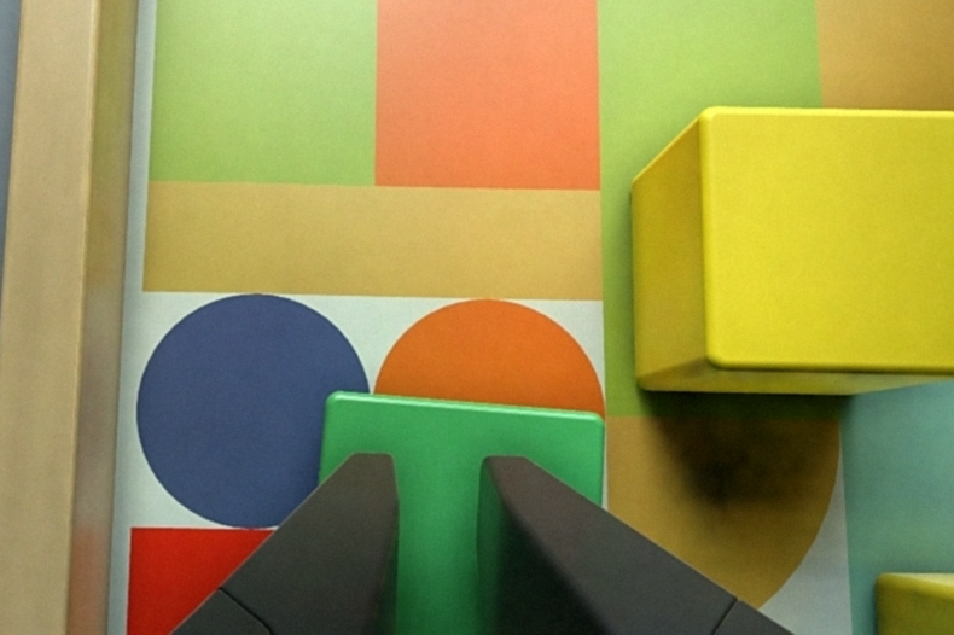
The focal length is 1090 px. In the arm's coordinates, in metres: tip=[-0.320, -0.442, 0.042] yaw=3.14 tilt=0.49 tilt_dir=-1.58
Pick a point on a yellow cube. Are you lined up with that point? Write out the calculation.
Yellow cube: pixel (860, 231)
Going straight down, the gripper lands at: (431, 504)
Gap right in the picture ≈ 0.046 m
Gap up in the picture ≈ 0.030 m
Picture right, in the arm's axes = (cos(yaw), sin(yaw)) = (cos(3.14), sin(3.14)) = (-1.000, 0.002)
Picture up, in the arm's axes = (-sin(yaw), cos(yaw)) = (-0.002, -1.000)
Move = gap right · picture right + gap up · picture up = 0.046 · (-1.000, 0.002) + 0.030 · (-0.002, -1.000) = (-0.046, -0.030) m
Target = tip + move = (-0.320, -0.442) + (-0.046, -0.030) = (-0.366, -0.472) m
Length of the move = √((-0.046)² + (-0.030)²) = 0.055 m
Lined up (within 0.02 m)? 0.055 ≥ 0.02, so no
